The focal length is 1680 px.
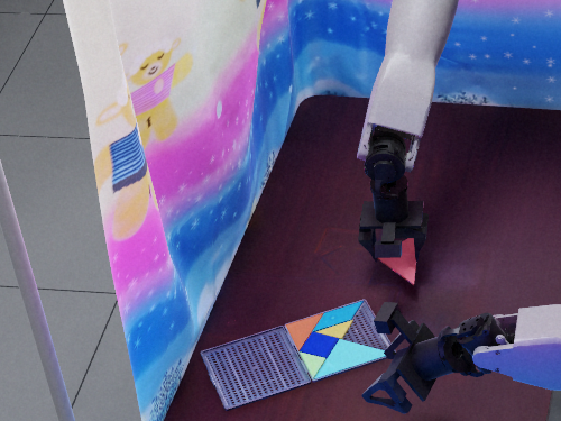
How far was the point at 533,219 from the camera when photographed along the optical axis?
2.957 metres

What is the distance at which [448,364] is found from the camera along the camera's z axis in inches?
94.19

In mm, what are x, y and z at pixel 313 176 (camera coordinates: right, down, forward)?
(62, -63, 3125)

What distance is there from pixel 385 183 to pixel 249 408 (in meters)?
0.432

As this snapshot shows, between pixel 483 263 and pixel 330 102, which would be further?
pixel 330 102

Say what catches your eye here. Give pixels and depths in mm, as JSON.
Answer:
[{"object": "orange triangle", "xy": [295, 329], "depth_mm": 2804}, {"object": "perforated tray", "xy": [303, 367], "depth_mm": 2733}, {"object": "blue parallelogram", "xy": [330, 316], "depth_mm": 2820}, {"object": "large light blue triangle", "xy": [347, 359], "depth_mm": 2734}]

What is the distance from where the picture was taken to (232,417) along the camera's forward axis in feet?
8.770

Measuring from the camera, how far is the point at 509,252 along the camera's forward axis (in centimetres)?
289.8

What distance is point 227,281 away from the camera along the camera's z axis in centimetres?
292.8

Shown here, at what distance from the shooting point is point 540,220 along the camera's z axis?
295.2cm

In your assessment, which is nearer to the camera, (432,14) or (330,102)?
(432,14)

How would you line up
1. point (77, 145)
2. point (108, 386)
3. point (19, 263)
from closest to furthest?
point (19, 263), point (108, 386), point (77, 145)

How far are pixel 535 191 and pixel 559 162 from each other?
0.094 meters

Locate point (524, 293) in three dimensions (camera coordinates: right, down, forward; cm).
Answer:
(41.0, 14.0, 281.2)

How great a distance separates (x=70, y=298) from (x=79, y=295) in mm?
22

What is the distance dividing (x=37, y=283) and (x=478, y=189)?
1467 mm

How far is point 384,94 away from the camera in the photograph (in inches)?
105.81

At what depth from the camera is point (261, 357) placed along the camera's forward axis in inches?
109.06
